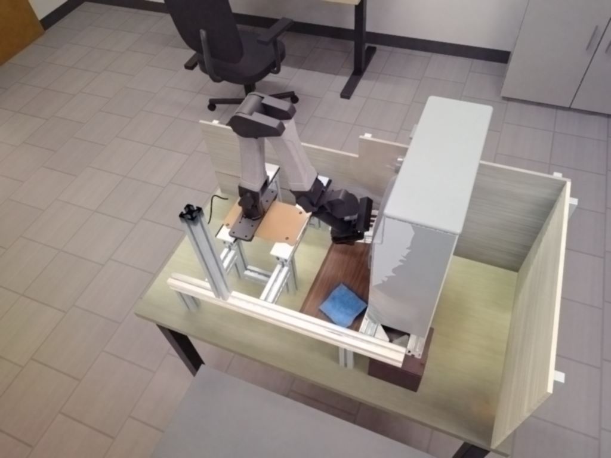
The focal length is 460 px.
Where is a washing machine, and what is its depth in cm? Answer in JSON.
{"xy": [397, 304], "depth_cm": 108.2}
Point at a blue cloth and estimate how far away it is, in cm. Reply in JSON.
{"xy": [345, 307], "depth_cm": 126.5}
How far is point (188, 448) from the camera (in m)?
1.197
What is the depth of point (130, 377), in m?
2.097
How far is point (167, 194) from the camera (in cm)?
280.1
